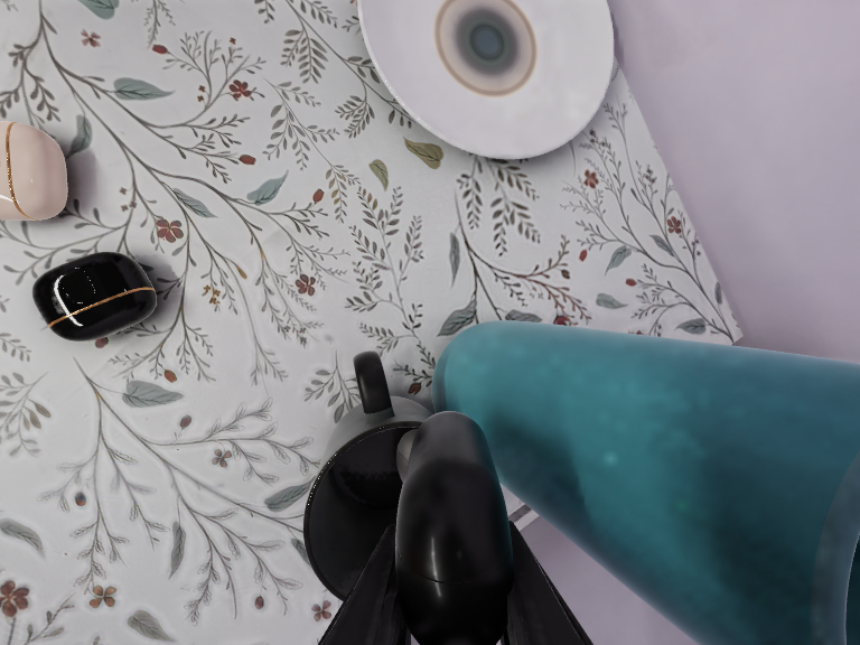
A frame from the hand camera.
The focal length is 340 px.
Query: The small black earbud case near (110, 301): how far in front of the fingers, along the direction the hand points?
Result: around 11.7 cm
Query: In the wrist camera's image, what's the vertical gap between the small black earbud case near (110, 301) and the gripper's pointing direction?
Result: up 2.7 cm
Query: How far laterally do the gripper fingers have to travel to be aligned with the small black earbud case near (110, 301)?
Result: left 19.1 cm
